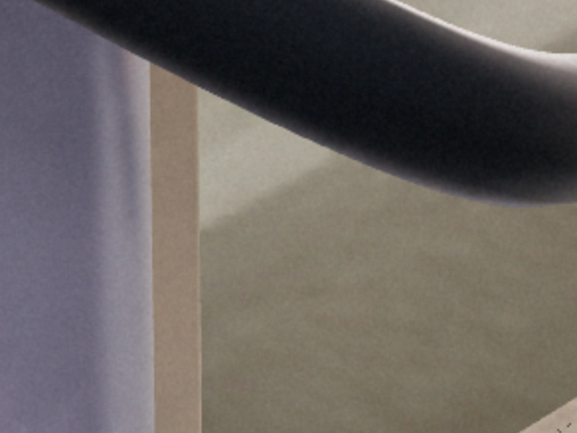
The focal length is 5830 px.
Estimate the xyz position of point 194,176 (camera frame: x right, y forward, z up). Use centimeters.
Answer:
(-2.4, 148.0, 1.0)

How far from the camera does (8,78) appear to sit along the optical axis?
562 millimetres

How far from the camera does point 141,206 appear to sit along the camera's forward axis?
0.591 metres

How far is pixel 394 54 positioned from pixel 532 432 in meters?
1.214

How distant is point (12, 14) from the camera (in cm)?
55.9

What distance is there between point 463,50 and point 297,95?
0.064 ft

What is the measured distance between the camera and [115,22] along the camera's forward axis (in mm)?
515

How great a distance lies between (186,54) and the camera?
51.7 cm

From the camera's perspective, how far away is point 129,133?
583mm

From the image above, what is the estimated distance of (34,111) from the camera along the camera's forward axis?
0.567 m

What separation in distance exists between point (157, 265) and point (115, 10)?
3.176 ft

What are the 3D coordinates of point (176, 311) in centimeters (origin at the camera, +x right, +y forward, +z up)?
(-2.9, 149.4, -2.4)

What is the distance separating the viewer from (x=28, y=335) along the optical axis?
22.76 inches

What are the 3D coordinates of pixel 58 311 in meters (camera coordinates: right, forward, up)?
(-0.023, 0.580, -0.009)

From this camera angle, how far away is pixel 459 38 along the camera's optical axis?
1.754 feet
